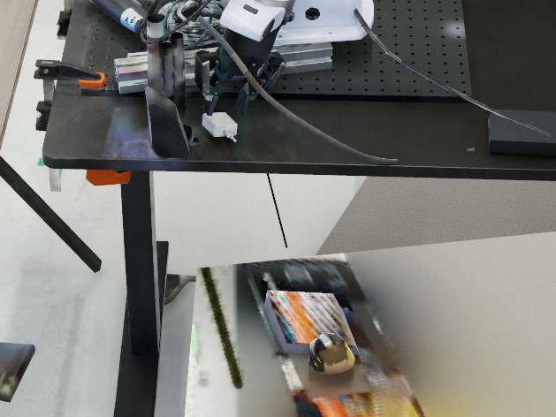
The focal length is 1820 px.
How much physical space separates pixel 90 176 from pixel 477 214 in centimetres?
114.9

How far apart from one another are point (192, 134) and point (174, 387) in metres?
0.851

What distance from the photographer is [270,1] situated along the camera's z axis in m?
2.538

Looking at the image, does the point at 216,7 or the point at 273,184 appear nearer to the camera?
the point at 216,7

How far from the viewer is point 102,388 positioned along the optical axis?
3406 mm

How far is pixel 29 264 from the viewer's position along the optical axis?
3673 millimetres

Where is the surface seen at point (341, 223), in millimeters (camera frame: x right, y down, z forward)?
(132, 30, 3777)

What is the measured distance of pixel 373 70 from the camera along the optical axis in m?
2.838

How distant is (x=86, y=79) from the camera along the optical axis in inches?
109.93

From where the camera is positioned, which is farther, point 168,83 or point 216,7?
point 216,7

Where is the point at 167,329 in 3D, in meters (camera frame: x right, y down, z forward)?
(-0.214, 0.236, 3.529)

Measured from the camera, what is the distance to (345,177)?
12.793 feet

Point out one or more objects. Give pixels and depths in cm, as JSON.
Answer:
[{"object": "white charger", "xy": [219, 125], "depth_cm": 268.7}, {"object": "black cylinder", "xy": [132, 13], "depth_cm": 286.6}]

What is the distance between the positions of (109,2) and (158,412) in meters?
0.842

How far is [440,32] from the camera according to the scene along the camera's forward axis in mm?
2923

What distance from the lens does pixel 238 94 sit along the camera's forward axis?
2791 mm

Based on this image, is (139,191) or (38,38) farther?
(38,38)

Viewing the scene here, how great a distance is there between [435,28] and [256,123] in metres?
0.375
